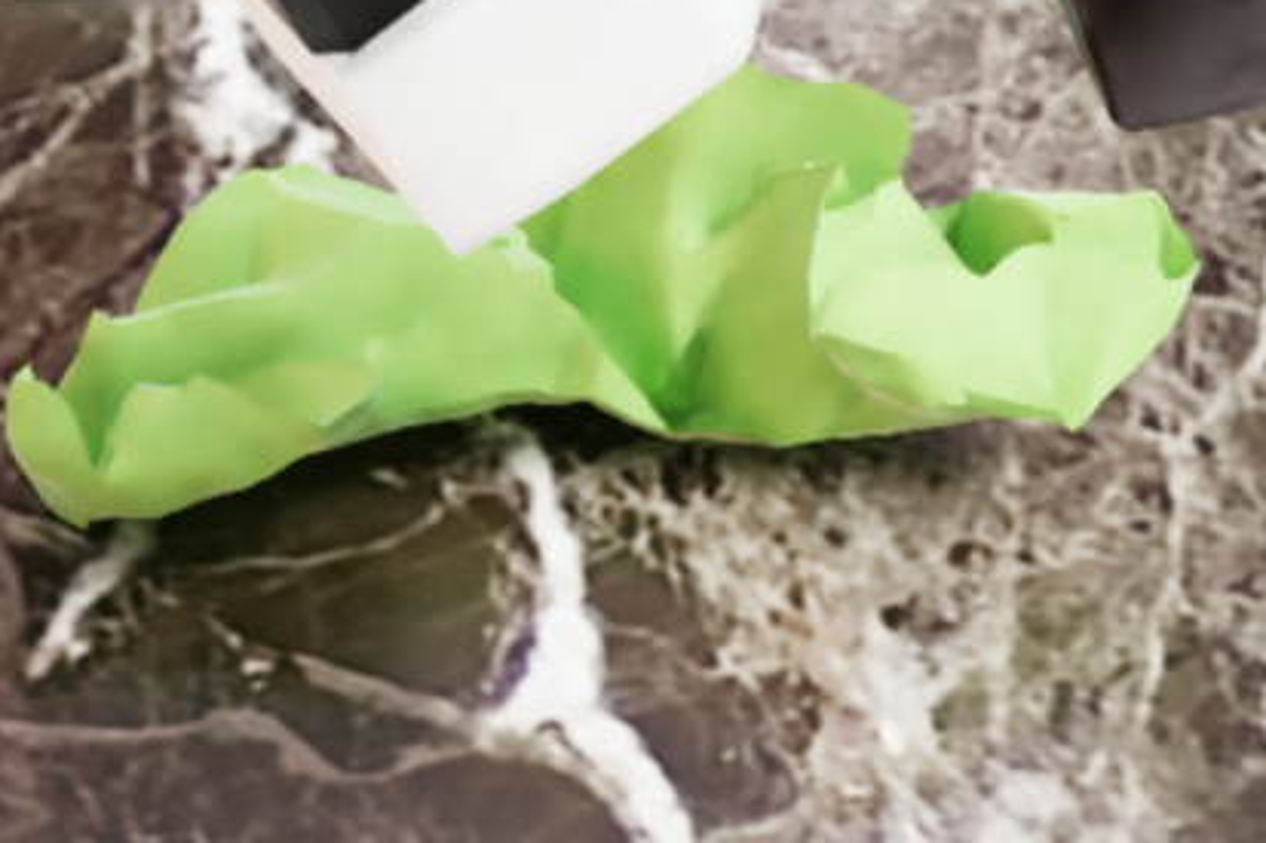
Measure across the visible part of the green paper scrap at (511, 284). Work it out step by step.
Actual size ≈ 10.1 cm
Edge pixels: (89, 326), (1170, 219)
Apparent size = √((1170 − 89)² + (326 − 219)²) = 1086 px
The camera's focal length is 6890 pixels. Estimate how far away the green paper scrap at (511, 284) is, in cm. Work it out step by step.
Distance = focal length × actual size ÷ apparent size = 6890 × 10.1 ÷ 1086 = 64.1 cm
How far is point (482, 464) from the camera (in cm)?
65.1
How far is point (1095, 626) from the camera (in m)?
0.629
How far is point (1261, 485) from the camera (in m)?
0.646
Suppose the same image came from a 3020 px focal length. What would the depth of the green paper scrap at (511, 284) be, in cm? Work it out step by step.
Distance = focal length × actual size ÷ apparent size = 3020 × 10.1 ÷ 1086 = 28.1 cm
